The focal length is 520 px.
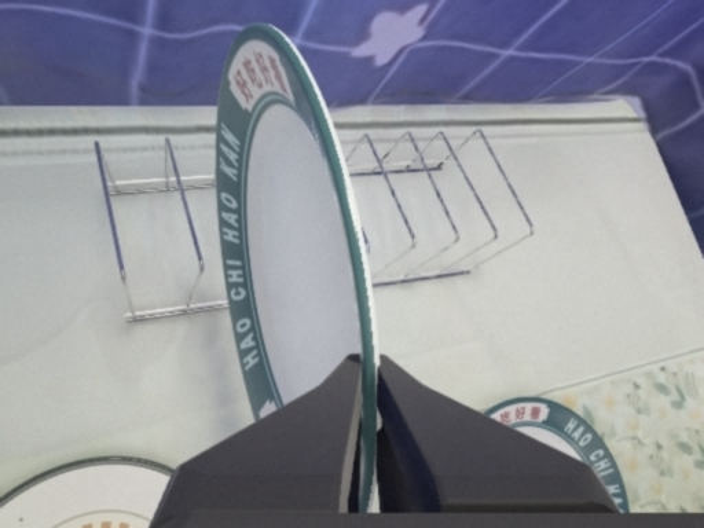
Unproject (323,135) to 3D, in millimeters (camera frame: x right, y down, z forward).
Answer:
(-6, -29, 118)

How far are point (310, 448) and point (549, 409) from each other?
0.447 metres

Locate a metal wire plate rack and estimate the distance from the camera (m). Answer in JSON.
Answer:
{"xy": [385, 164], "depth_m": 0.473}

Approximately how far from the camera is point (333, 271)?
16.5 centimetres

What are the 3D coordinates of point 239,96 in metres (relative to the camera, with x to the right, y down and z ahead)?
(-0.044, -0.066, 0.205)

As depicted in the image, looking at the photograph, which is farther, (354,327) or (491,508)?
(354,327)

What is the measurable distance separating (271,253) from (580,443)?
14.62 inches

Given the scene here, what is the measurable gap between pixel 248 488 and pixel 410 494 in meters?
0.027

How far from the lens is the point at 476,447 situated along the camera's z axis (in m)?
0.064

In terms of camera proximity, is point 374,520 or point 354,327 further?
point 354,327

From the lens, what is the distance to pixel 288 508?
0.168 feet

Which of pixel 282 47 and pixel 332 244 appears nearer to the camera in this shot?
pixel 282 47

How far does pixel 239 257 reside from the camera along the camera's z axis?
26.2 centimetres

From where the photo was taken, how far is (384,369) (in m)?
0.110

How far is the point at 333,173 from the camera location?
0.115 meters

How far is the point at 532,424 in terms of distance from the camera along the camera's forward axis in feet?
1.495

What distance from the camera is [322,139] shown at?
0.118 meters

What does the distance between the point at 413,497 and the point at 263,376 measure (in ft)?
0.623
